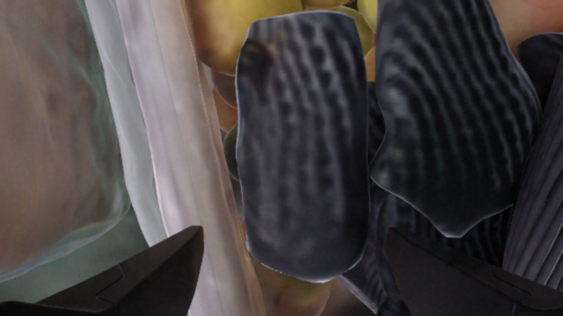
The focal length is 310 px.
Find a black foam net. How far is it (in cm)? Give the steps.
Location: (434, 99)
Edge pixels: (382, 114), (539, 122)
Span in the image = sqrt((539 - 382)**2 + (122 - 114)**2) = 157 px
True span ~ 6.0 cm
Distance = focal length * true span / span in the image = 310 * 6.0 / 157 = 11.8 cm
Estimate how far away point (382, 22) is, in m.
0.12
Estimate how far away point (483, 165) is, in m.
0.11
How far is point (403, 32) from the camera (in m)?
0.11
